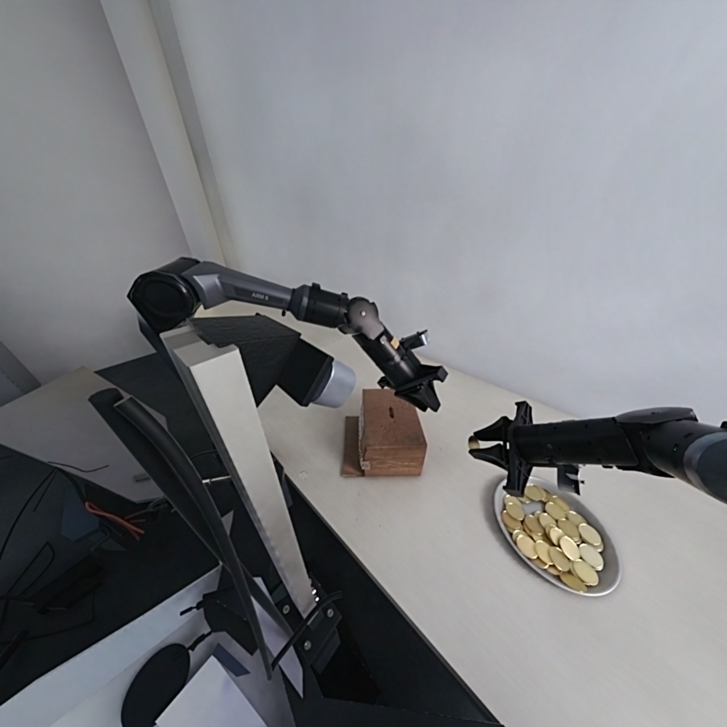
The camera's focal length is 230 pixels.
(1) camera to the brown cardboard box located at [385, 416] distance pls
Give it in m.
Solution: 0.568 metres.
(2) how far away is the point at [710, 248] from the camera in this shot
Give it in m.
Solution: 0.448 metres.
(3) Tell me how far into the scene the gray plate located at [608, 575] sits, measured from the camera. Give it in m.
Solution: 0.397 metres.
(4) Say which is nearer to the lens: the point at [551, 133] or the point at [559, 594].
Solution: The point at [559, 594].
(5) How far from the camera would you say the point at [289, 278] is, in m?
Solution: 1.412 metres.
